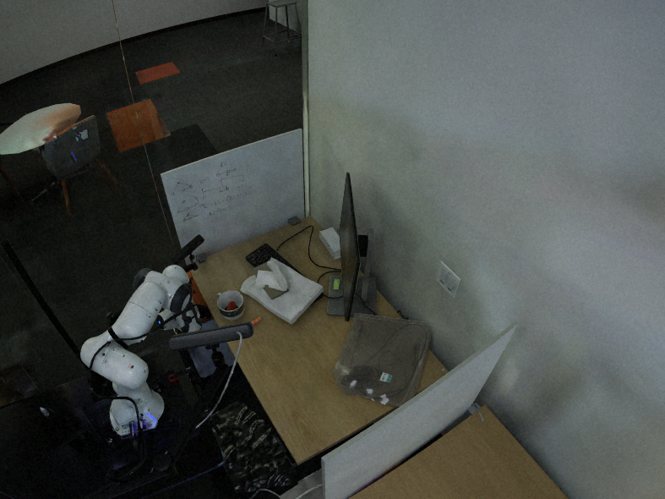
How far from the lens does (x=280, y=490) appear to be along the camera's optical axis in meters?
2.027

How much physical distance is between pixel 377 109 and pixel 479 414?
4.159 ft

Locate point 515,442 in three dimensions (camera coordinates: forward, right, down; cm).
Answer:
(150.4, 71.5, 75.0)

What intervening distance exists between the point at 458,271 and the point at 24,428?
6.117ft

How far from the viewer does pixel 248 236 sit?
2.342 m

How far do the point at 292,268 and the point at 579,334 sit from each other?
4.457 ft

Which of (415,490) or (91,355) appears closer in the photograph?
(91,355)

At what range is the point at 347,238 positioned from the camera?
1761mm

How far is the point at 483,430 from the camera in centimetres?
154.9

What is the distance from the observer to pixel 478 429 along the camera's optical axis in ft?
5.095

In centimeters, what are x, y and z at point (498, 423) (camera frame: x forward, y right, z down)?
(156.7, 65.8, 68.5)

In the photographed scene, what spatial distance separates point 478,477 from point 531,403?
337 mm

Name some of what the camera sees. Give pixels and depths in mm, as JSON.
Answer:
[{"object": "white packet", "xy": [270, 276], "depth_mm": 2045}, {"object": "black monitor", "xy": [349, 265], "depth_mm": 1679}, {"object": "plastic bag", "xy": [384, 367], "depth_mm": 1741}]

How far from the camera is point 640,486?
3.369ft

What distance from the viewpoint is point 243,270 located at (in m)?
2.152

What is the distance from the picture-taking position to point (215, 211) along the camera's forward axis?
6.946 feet

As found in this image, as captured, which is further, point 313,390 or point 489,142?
point 313,390

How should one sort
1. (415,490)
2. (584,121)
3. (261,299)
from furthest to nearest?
(261,299)
(415,490)
(584,121)
